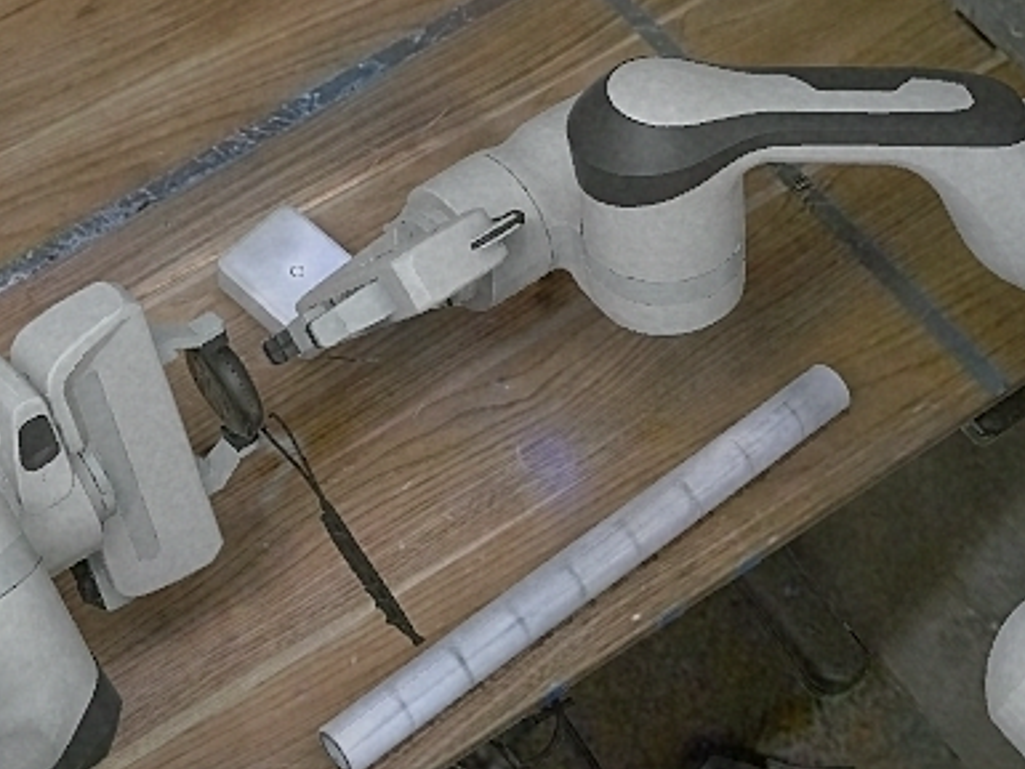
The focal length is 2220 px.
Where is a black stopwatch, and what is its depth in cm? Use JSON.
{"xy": [227, 376], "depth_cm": 129.4}
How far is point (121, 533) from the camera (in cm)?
129.8
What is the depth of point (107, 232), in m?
1.663
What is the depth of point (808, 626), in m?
2.375
